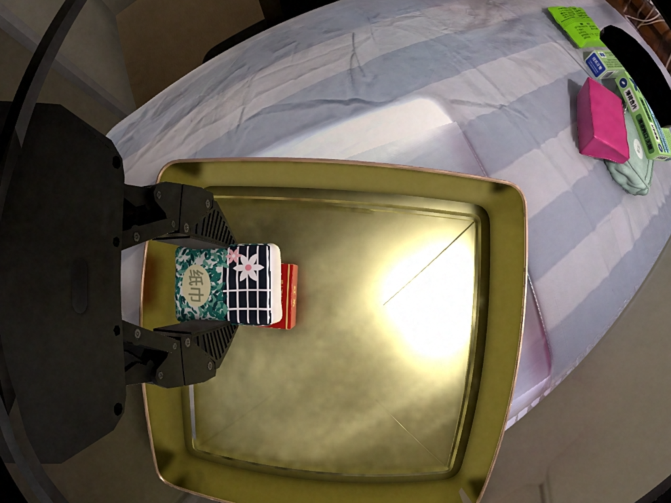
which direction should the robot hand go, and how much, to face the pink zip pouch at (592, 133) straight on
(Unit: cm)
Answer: 36.4 centimeters to the right, 15.7 centimeters up
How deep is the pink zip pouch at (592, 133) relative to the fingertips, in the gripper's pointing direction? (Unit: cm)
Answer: 3.4 centimeters
